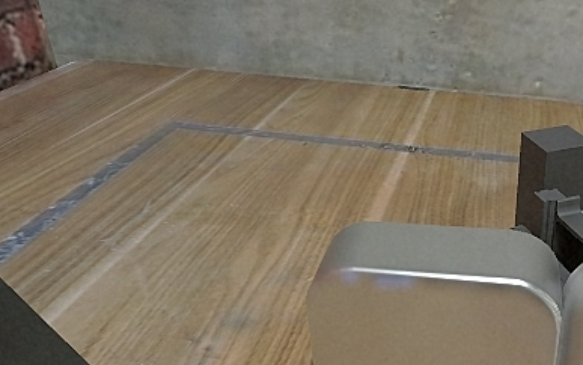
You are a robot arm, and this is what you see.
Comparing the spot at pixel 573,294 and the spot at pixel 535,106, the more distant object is the spot at pixel 535,106.
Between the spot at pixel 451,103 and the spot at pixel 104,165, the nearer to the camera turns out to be the spot at pixel 104,165.
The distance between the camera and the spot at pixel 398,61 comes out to 89.0 cm.
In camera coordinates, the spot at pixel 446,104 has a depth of 83.0 cm.
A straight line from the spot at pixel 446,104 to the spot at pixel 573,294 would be 72.5 cm long.
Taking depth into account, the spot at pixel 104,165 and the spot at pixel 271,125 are 19.0 cm apart.
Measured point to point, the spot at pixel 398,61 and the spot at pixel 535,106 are 19.6 cm apart.
